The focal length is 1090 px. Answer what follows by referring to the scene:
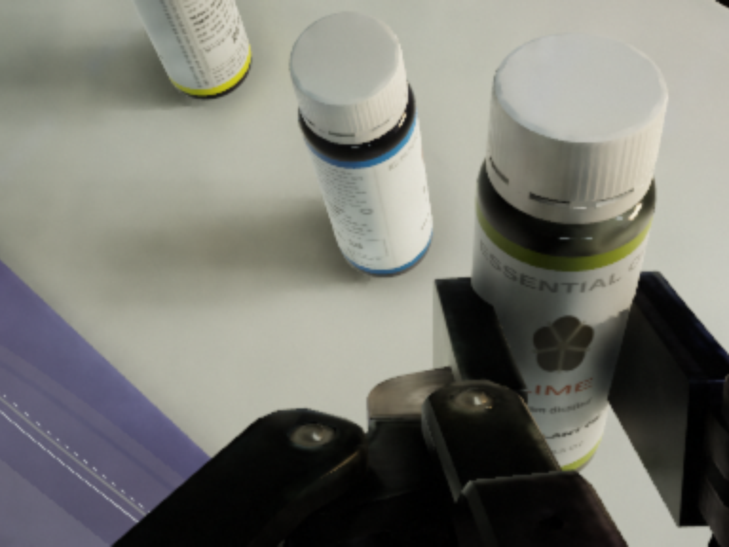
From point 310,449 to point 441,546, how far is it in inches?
0.81

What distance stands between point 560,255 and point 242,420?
13.5 centimetres

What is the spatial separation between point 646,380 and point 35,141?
20.0 cm

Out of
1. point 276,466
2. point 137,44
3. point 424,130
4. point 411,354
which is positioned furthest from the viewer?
point 137,44

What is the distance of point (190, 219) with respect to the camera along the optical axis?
0.922 ft

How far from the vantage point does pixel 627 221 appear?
0.139 m

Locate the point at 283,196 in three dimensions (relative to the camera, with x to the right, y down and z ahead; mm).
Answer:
(-21, -20, 280)

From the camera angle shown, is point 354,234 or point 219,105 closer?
point 354,234

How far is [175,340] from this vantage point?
268 millimetres

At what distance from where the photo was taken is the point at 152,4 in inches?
10.08

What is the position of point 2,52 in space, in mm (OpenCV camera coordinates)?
(-104, -63, 310)

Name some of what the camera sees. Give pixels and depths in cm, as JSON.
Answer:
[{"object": "white bottle", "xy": [369, 196], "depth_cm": 22.6}]

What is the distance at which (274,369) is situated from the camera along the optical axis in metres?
0.262

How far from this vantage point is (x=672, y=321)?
149mm

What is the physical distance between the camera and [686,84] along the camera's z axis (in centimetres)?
28.0

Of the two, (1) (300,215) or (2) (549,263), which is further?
(1) (300,215)

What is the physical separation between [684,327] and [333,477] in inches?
2.32

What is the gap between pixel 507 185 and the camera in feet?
0.451
